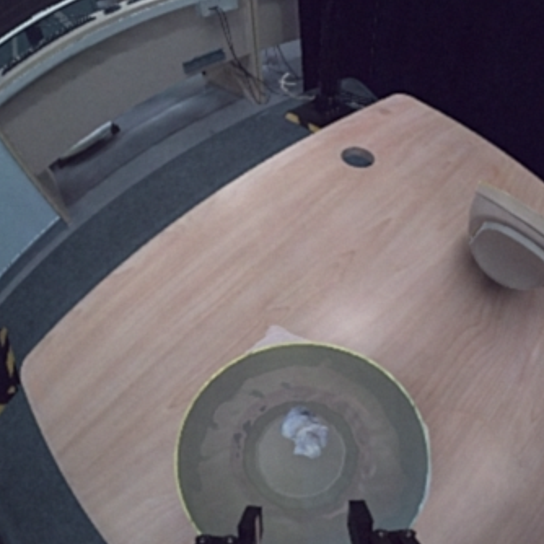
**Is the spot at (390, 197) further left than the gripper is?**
no

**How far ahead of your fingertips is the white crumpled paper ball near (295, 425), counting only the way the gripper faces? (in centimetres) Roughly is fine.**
about 12 centimetres

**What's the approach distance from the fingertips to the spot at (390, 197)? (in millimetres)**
about 238 millimetres

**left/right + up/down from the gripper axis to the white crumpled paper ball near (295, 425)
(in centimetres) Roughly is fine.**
left by 1 centimetre and up by 1 centimetre

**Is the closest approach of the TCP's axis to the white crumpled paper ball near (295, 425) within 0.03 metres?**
yes

